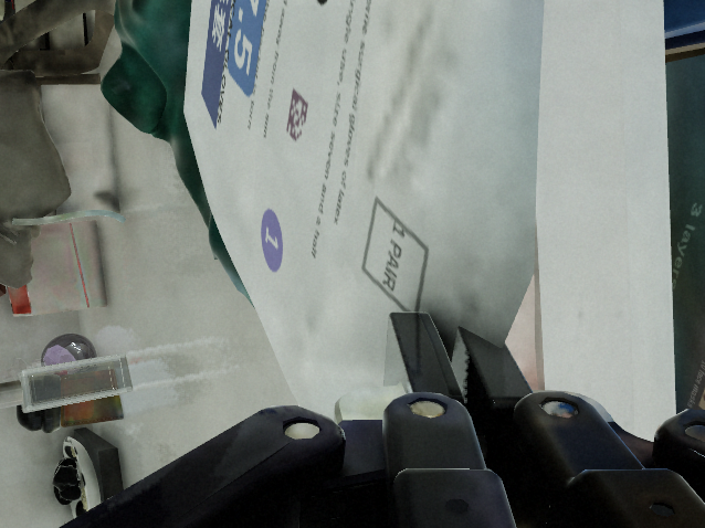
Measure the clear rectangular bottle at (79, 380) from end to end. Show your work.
Real size ≈ 8.4 cm
Edges: (22, 391), (129, 371)
Apparent size = √((129 - 22)² + (391 - 371)²) = 109 px
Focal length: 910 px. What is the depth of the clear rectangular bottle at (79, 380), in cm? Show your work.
Depth = focal length × real size / apparent size = 910 × 8.4 / 109 = 70.1 cm
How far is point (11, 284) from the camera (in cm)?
64.6
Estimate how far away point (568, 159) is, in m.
0.284
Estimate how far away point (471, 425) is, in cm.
12.2
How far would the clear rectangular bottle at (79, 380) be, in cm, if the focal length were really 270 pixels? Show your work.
Depth = focal length × real size / apparent size = 270 × 8.4 / 109 = 20.8 cm
